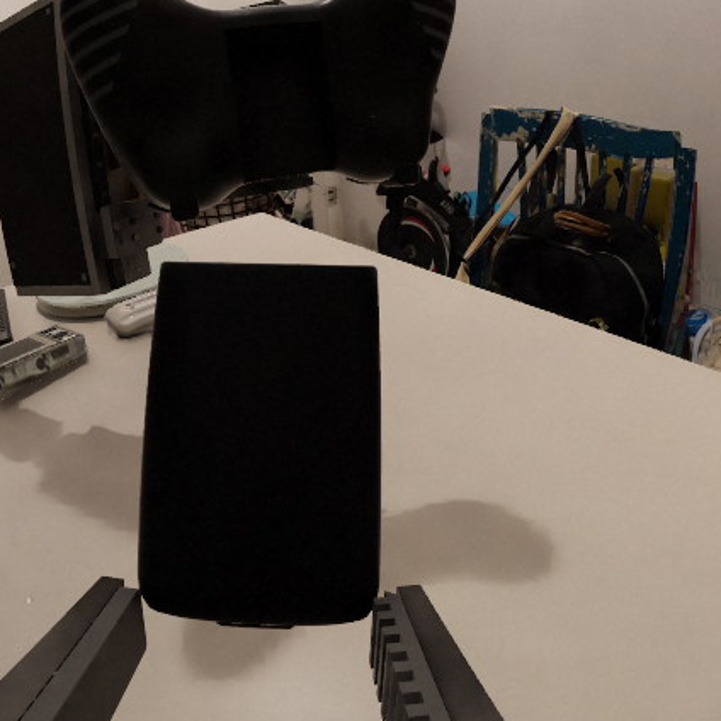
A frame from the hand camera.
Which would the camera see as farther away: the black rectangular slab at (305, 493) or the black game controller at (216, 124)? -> black game controller
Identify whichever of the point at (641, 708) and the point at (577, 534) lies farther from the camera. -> point at (577, 534)
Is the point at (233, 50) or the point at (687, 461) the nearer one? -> point at (233, 50)
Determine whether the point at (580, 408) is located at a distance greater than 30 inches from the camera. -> no
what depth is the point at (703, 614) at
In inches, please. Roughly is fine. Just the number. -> 7
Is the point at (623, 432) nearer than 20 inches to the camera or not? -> yes
